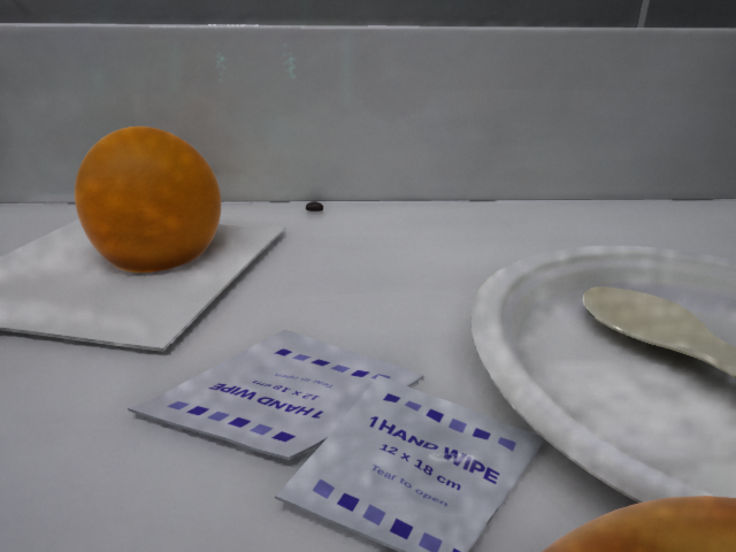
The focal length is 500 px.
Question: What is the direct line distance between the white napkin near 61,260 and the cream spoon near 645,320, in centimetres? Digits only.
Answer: 25.8

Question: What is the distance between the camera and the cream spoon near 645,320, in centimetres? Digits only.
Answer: 19.0

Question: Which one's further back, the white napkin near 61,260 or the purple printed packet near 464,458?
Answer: white napkin

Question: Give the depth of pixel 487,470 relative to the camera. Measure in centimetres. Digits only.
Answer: 13.0

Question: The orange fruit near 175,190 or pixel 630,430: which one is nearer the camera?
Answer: pixel 630,430

